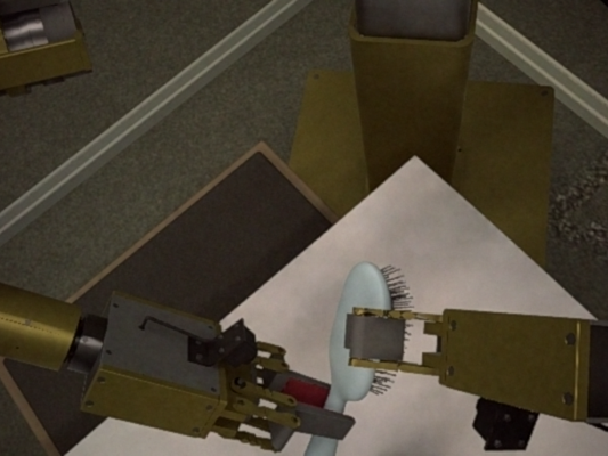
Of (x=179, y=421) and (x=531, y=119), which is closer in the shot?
(x=179, y=421)

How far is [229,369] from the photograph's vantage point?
50.1 cm

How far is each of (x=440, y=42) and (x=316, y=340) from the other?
1.196 ft

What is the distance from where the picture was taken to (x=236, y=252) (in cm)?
103.4

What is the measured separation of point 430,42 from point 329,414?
42.4 cm

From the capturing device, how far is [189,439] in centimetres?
71.2

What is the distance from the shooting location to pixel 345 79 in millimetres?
1329

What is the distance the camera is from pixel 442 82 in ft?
2.517

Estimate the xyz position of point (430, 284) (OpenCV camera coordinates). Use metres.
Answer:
(0.148, 0.066, 0.737)

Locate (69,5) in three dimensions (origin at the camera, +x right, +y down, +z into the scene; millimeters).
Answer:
(-231, -219, 626)

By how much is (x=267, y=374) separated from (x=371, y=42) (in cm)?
39.6

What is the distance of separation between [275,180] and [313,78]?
36.6 cm

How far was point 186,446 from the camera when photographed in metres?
0.710

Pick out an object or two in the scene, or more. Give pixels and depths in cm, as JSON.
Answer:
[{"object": "light blue hairbrush", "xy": [375, 290], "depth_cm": 46.4}]

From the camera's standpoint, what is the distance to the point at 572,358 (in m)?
0.247

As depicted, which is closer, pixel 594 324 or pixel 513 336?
pixel 594 324

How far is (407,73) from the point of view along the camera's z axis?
763 mm

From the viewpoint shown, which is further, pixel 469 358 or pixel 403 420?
pixel 403 420
